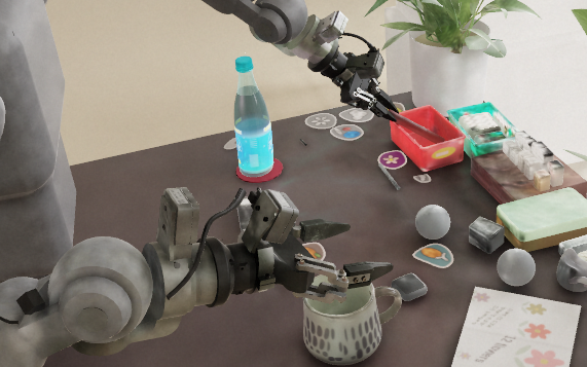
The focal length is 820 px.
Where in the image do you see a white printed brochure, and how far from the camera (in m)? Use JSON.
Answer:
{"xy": [509, 327], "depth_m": 1.150}

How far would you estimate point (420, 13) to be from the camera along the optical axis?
1628 millimetres

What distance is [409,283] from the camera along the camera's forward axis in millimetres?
1238

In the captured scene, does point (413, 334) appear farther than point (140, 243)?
No

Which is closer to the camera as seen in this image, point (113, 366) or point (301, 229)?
point (301, 229)

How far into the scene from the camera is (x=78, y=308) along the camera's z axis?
28.65 inches

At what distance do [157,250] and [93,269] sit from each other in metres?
0.07

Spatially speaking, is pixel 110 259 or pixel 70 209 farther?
pixel 70 209

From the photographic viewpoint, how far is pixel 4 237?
1069 mm

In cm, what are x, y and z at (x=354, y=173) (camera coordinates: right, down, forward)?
(11.3, -1.9, 153.2)

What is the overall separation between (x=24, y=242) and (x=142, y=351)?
24.1cm

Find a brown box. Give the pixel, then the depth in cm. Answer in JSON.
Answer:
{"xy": [496, 169], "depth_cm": 142.9}

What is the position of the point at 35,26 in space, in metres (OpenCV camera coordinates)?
(-0.324, -0.198, 1.033)

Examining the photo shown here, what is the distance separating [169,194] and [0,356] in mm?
208

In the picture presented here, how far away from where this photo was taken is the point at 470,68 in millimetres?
1609

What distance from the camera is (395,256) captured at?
131.5 centimetres

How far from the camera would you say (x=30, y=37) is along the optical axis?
3.228 ft

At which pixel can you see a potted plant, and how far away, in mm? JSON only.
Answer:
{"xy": [456, 45], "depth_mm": 1567}

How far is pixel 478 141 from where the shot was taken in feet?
4.93

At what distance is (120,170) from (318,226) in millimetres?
795
